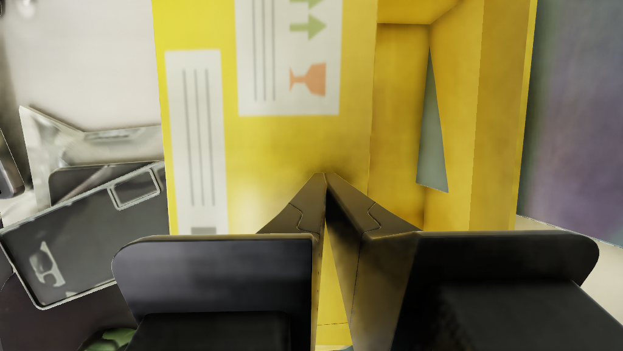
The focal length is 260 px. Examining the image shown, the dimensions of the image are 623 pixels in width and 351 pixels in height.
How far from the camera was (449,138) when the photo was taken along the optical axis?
0.169 meters

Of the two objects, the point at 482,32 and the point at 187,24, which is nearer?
the point at 187,24

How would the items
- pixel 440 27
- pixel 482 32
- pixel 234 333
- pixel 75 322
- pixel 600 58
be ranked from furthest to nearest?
pixel 75 322, pixel 440 27, pixel 482 32, pixel 600 58, pixel 234 333

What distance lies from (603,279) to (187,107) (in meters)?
0.186

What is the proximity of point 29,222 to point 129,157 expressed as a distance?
81mm

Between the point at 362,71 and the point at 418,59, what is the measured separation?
4.38 inches

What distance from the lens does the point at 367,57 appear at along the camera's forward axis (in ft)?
0.344

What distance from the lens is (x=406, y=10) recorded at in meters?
0.162

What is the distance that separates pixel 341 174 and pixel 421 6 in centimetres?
12.5

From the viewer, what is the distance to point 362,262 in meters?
0.061

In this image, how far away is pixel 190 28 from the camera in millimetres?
101

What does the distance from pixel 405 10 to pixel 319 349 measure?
8.56 inches

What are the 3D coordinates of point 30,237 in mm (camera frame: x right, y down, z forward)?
(-202, 45, 185)

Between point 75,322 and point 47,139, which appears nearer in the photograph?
point 47,139

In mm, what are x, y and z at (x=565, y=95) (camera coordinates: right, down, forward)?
(108, -34, 109)

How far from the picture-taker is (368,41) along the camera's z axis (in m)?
0.104

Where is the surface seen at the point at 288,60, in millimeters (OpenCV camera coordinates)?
(-10, -47, 104)

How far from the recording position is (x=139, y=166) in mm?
182

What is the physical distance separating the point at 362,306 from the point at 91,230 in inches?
8.11

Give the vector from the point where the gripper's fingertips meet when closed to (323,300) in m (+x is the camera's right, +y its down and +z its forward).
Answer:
(0.001, 0.056, 0.012)

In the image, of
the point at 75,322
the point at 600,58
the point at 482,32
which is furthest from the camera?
the point at 75,322

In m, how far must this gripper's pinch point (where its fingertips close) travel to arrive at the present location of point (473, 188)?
0.094

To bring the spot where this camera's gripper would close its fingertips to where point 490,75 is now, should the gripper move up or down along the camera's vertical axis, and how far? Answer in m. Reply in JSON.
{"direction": "up", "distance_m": 0.054}

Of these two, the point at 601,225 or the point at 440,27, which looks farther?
the point at 440,27

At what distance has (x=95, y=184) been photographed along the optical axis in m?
0.184

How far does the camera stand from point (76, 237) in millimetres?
183

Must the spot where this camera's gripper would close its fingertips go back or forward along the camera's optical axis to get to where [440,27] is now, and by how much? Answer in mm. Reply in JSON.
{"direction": "forward", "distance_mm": 61}
